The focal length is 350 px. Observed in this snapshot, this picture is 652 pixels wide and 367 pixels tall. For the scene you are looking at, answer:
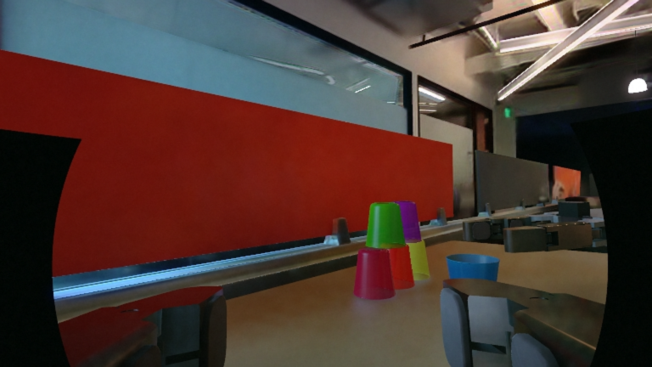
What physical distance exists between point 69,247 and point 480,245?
114.2cm

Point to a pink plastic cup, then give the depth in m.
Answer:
[379,274], 0.624 m

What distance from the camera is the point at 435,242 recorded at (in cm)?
133.1

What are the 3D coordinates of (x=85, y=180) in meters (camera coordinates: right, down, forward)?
(-0.362, -0.004, 0.526)

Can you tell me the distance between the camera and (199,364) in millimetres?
119

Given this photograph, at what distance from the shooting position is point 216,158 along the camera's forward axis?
2.257 ft

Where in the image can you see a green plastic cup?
[385, 228]

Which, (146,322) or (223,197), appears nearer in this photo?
(146,322)

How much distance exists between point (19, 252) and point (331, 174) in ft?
3.023

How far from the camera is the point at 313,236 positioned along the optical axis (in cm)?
87.7

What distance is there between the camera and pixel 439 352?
16.38 inches

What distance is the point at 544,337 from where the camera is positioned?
0.072 metres

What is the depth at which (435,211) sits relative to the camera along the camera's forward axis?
137.7 centimetres

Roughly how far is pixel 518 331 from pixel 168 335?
103 millimetres

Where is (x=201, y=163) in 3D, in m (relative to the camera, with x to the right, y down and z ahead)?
(-0.236, -0.038, 0.664)

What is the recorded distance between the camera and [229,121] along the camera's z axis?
710 mm

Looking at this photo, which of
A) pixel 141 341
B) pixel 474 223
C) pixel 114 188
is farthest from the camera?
pixel 474 223

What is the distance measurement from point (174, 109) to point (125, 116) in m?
0.084

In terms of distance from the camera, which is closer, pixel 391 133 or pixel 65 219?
pixel 65 219
